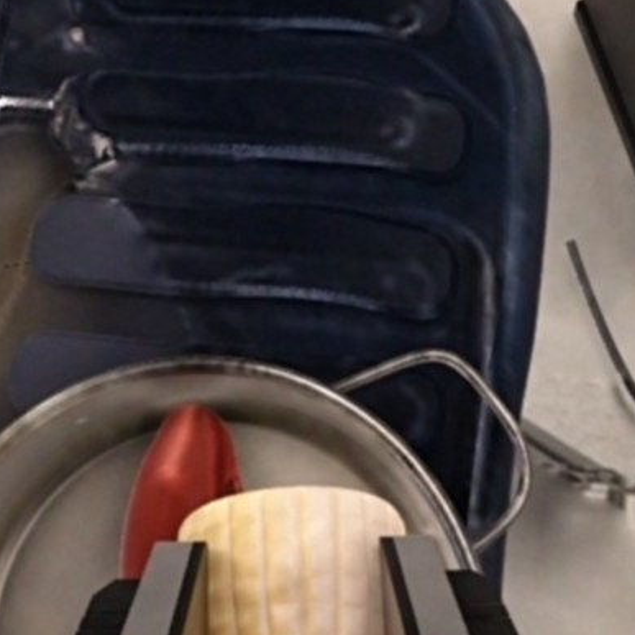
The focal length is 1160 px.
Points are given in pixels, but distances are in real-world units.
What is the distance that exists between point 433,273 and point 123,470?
0.235 feet

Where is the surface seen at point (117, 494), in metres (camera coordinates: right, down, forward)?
(-0.039, 0.034, 0.222)

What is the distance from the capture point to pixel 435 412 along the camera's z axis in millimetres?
221

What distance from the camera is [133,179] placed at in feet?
0.784

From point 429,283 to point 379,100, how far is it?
39 millimetres

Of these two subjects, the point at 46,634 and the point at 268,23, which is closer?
the point at 46,634

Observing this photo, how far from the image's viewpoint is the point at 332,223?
0.231 meters

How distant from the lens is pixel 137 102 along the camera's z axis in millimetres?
241

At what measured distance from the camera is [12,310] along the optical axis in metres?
0.236

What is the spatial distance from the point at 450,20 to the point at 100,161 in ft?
0.253

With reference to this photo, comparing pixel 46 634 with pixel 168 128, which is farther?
pixel 168 128

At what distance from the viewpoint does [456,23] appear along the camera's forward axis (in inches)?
9.41

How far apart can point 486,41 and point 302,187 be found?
0.048m

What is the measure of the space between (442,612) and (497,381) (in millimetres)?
104

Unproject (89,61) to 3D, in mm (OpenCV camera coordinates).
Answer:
(-48, -54, 245)

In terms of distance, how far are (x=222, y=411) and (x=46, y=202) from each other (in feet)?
0.193

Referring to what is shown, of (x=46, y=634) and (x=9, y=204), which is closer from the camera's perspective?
(x=46, y=634)

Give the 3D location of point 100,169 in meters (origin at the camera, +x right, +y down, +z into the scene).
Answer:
(-0.045, -0.030, 0.240)

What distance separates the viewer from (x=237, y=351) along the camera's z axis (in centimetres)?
22.7

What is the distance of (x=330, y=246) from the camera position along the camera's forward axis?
0.230 metres

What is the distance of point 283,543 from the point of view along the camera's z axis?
0.486 ft
